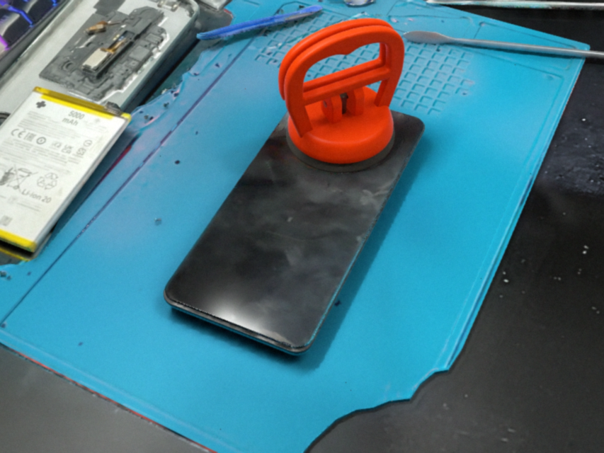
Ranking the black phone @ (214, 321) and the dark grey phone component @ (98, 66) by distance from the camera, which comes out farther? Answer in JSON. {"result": "dark grey phone component"}
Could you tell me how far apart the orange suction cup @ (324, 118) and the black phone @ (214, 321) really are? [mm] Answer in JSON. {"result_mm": 126}
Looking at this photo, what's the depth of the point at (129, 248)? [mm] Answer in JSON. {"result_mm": 402}
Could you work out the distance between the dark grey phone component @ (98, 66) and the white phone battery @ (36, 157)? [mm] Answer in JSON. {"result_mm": 76}
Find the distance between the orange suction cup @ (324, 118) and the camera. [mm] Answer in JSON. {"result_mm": 417}
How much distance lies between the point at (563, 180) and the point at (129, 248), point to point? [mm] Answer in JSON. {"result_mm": 231}
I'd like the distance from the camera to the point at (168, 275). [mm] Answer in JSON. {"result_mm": 390}
